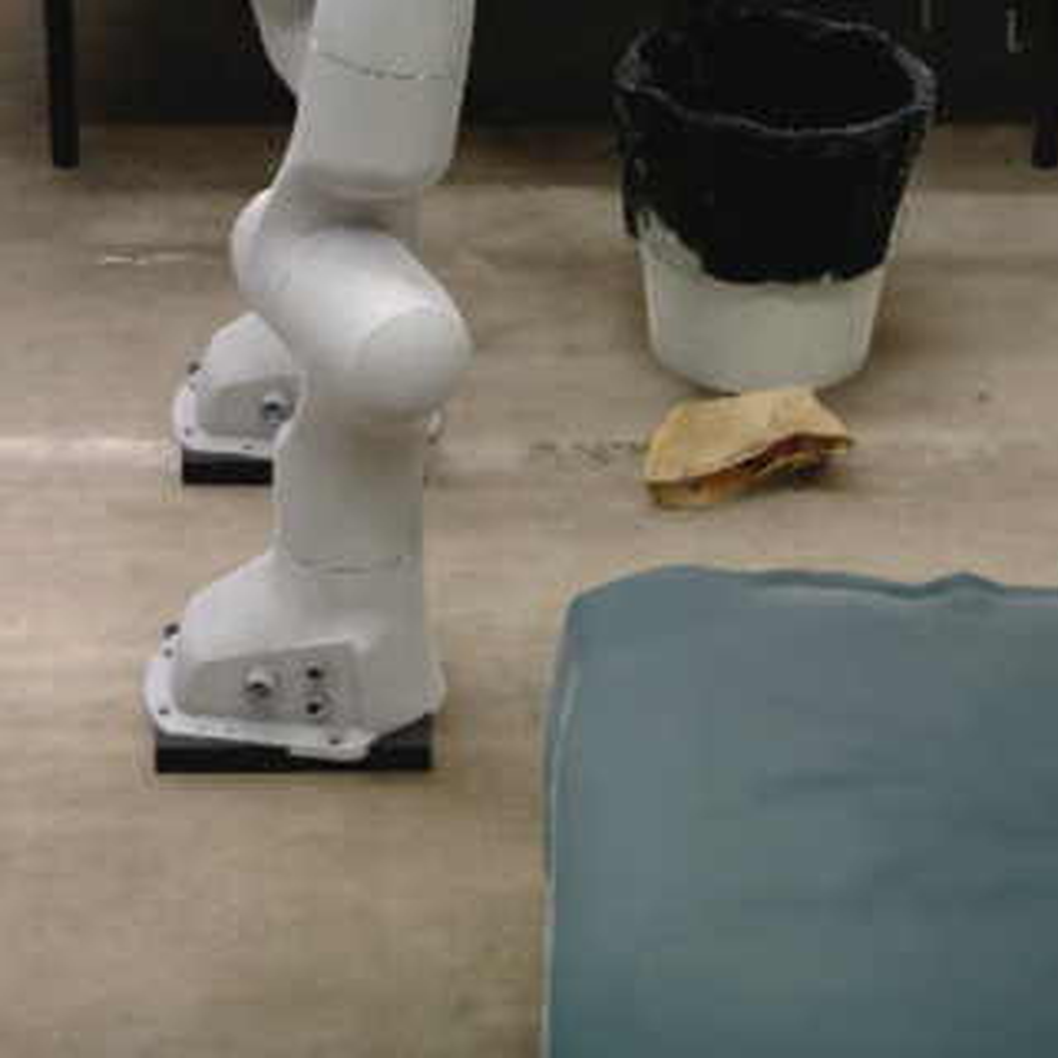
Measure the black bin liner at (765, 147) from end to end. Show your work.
Physical size ≈ 26.6 cm
Edge pixels: (614, 140), (917, 155)
Size in pixels = √((917 − 614)² + (155 − 140)²) = 303 px
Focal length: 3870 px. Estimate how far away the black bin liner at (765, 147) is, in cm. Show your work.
Depth = focal length × physical size / size in pixels = 3870 × 26.6 / 303 = 339.7 cm
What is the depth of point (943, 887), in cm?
225.3
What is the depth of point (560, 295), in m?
3.55
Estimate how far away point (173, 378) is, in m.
3.37
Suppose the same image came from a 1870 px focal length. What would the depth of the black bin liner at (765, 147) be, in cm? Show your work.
Depth = focal length × physical size / size in pixels = 1870 × 26.6 / 303 = 164.2 cm
